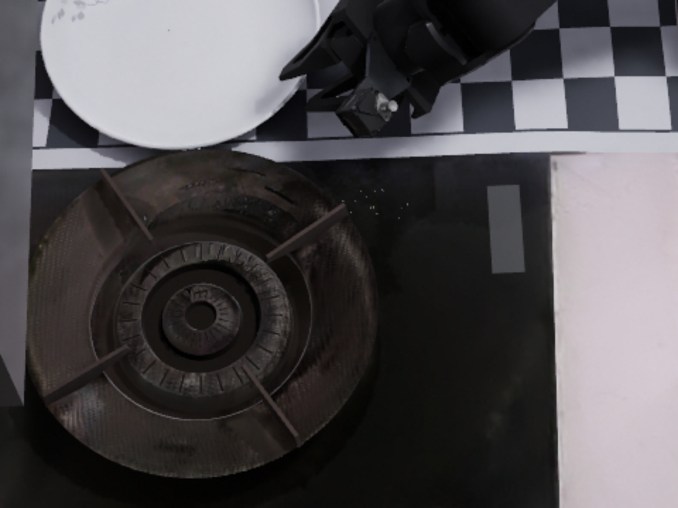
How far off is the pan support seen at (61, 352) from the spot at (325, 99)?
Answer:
0.9 feet
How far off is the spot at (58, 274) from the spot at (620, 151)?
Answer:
1.4 feet
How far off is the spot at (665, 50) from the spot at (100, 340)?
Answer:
1.6 feet
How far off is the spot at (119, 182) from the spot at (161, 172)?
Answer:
0.1 feet
